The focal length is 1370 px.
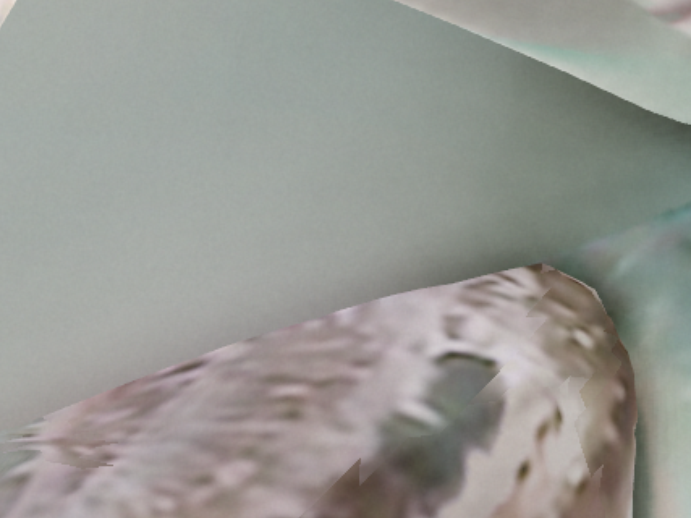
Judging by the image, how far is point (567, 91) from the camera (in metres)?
0.202

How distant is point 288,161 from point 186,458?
0.247ft

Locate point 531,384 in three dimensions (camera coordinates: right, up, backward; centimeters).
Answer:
(2.1, -1.4, -15.4)

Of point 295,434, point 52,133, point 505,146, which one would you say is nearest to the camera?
point 295,434

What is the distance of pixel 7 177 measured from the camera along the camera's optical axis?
247mm

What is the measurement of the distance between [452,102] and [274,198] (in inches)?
1.27

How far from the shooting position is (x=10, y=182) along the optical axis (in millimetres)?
246

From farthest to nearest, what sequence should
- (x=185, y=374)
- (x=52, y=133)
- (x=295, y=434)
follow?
1. (x=52, y=133)
2. (x=185, y=374)
3. (x=295, y=434)

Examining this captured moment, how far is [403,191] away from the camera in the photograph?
208mm

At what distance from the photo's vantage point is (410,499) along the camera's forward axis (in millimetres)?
146

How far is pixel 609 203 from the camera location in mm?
192

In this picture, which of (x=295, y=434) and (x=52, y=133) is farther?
(x=52, y=133)

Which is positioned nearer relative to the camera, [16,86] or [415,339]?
[415,339]

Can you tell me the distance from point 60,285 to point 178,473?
8.4cm

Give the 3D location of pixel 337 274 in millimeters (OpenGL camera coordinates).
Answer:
(-1, -2, -207)

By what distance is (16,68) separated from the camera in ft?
0.845

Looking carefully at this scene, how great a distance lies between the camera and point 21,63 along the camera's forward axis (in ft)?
0.845

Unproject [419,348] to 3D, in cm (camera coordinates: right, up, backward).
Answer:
(0.9, -1.1, -16.0)

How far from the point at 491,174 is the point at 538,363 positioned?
51 mm

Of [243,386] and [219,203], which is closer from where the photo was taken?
[243,386]

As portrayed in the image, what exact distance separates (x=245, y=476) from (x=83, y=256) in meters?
0.091

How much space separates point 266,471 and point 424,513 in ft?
0.059

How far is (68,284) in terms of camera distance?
23.1 cm
